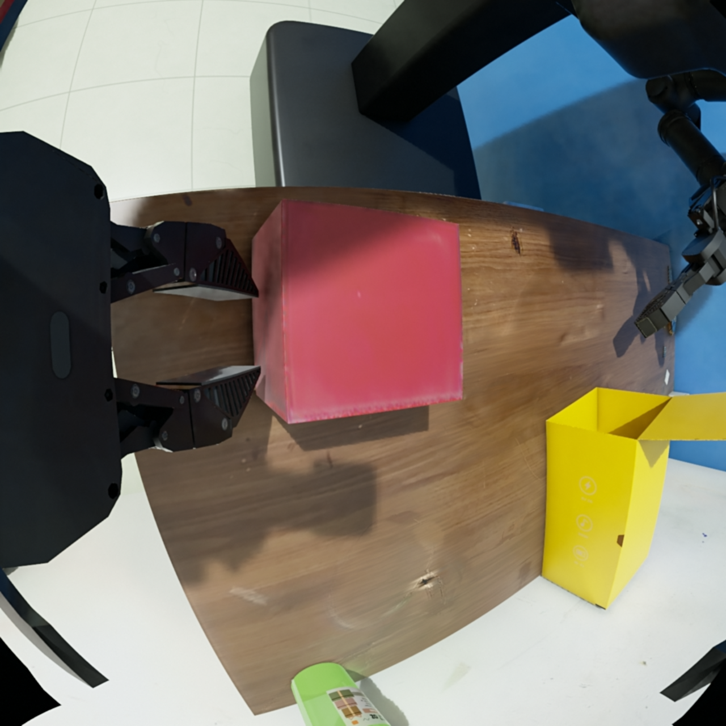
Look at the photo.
- In the actual world, the red box at (329, 325) is how far from the yellow box at (624, 466)?
- ~343 mm
- I want to know how far the red box at (329, 325) is from the camera.
- ~179 mm
- Does the surface at (315, 96) lie farther from the camera than the surface at (513, 145)? Return a boolean.
- False
- How far is the surface at (372, 629) from the surface at (464, 449)?
- ~217 mm
- Let me check the distance from the surface at (102, 89) to the surface at (513, 145).
- ~1306 mm
- The surface at (315, 96) to the surface at (559, 160), how far?
- ~693 mm
